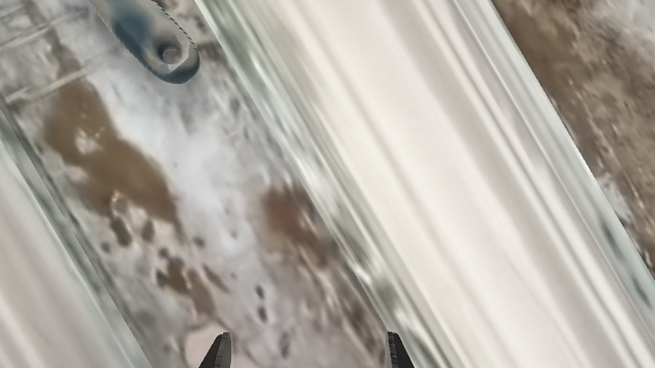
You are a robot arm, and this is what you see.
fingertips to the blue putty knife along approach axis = 182 millimeters
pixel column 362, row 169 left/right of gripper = right
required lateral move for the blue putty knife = left
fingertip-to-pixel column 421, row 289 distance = 162 millimeters
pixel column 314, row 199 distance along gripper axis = 145 millimeters
